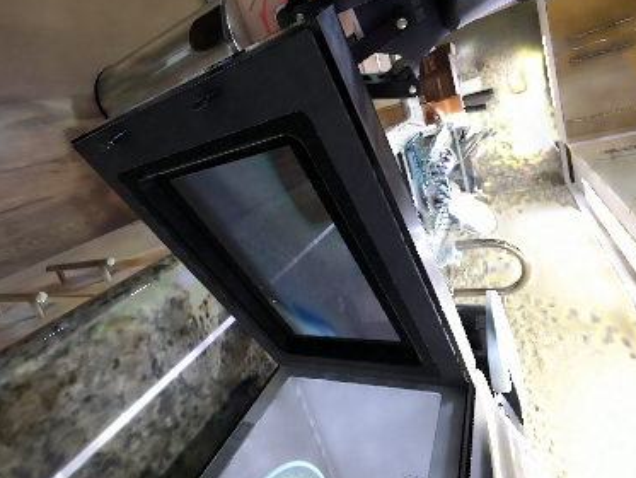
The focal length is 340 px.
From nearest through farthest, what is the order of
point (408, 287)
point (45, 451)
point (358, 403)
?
point (408, 287) → point (45, 451) → point (358, 403)

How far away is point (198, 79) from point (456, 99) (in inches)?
65.81

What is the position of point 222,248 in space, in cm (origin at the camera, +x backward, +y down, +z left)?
(-36.3, 0.4, 10.1)

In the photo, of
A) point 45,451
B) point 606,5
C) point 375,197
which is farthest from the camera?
point 606,5

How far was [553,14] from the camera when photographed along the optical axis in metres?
1.27

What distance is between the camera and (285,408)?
47.5 cm

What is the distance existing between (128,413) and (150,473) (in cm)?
6.8

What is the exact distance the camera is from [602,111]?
1345 millimetres

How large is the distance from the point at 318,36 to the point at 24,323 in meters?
0.52

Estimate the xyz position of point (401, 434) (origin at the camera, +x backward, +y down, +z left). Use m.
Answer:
(-0.443, 0.227, -0.101)

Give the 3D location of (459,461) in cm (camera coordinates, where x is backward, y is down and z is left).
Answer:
(-29.9, 17.3, -11.4)

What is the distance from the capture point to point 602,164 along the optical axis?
109.9 centimetres

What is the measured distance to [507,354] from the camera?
505 millimetres

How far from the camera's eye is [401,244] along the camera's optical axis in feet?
0.81

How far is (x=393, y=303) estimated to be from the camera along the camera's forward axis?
30.3 centimetres

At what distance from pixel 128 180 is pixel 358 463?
471 mm

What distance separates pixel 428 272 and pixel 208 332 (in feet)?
0.98

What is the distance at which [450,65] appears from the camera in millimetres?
1479

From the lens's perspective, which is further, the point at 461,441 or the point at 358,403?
the point at 358,403

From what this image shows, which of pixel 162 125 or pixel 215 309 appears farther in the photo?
pixel 215 309

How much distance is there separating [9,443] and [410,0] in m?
0.43

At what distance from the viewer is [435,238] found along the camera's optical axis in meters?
1.54
